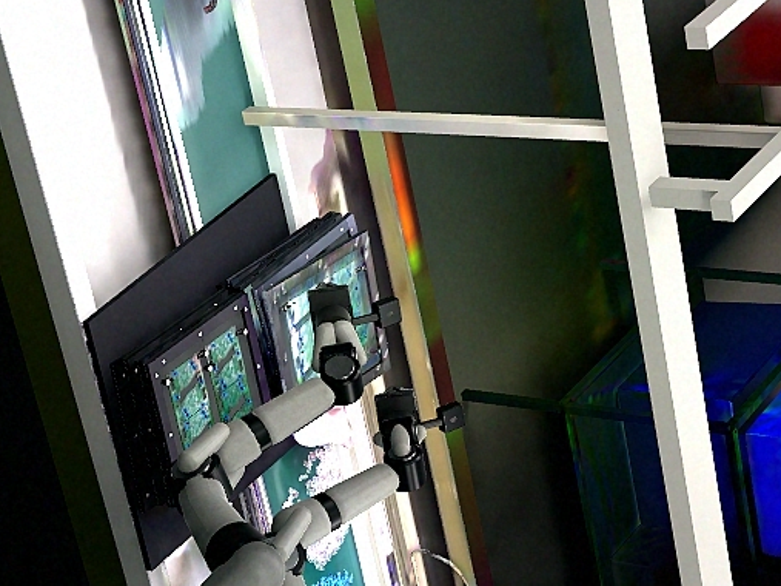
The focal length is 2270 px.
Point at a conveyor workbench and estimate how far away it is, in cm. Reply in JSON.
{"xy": [31, 147], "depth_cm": 339.3}
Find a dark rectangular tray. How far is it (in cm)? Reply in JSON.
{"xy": [322, 241], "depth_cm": 380.0}
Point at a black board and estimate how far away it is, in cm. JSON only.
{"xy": [210, 250], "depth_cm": 373.1}
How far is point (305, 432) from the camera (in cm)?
394.6
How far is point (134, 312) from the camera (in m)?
3.588
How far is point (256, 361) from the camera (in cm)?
373.3
